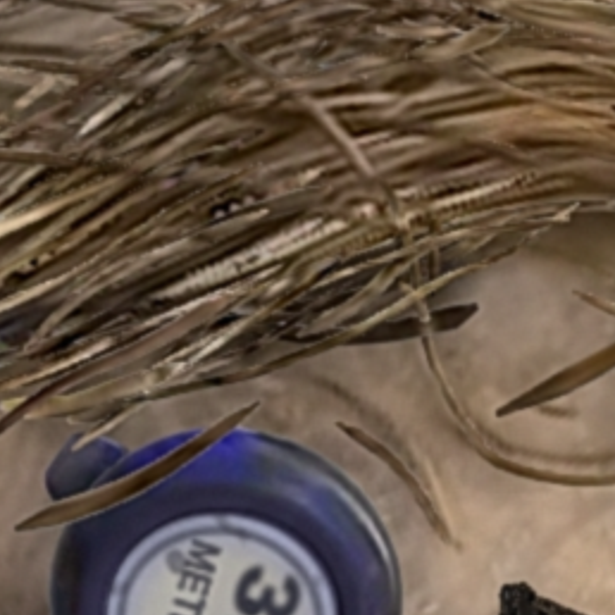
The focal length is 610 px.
Prompt: dist point column 506, row 151 to point column 384, row 175?
1) 4.2 cm
2) 2.3 cm
3) 7.6 cm
4) 13.6 cm
Response: 2

Prompt: Along the viewing direction, how far away is point column 189, row 435?
1) 2.6 cm
2) 4.9 cm
3) 9.3 cm
Response: 3

Prompt: Say the depth of point column 56, row 117.
1) 10.9 cm
2) 15.6 cm
Response: 1

Prompt: For the log: distance between point column 125, row 497 and point column 384, row 239?
1) 10.6 cm
2) 6.9 cm
Response: 2

Prompt: Which of the two, point column 384, row 175 or point column 125, row 497, is further from the camera?
1) point column 384, row 175
2) point column 125, row 497
Response: 1

Prompt: What's the length of the vector from point column 56, row 117 to point column 189, row 435?
1) 3.9 cm
2) 6.7 cm
Response: 2

